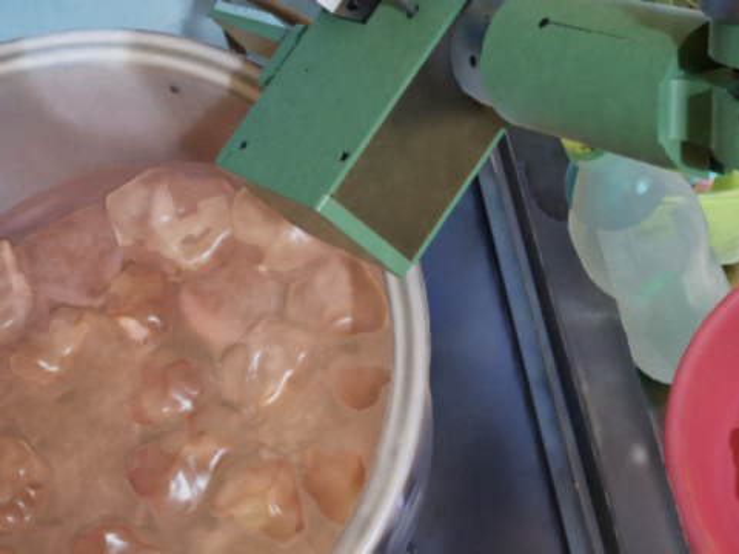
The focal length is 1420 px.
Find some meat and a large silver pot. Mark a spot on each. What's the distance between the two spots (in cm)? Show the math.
Meat: pixel (151, 199), depth ≈ 70.3 cm
Large silver pot: pixel (70, 251), depth ≈ 70.0 cm
Difference across the image ≈ 4.7 cm
Depth difference = 70.3 - 70.0 = 0.3 cm
Total distance = sqrt(difference across the image^2 + depth difference^2) = sqrt(4.7^2 + 0.3^2) = 4.7 cm
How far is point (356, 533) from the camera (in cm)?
53.8
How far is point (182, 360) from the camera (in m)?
0.68
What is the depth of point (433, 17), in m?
0.44
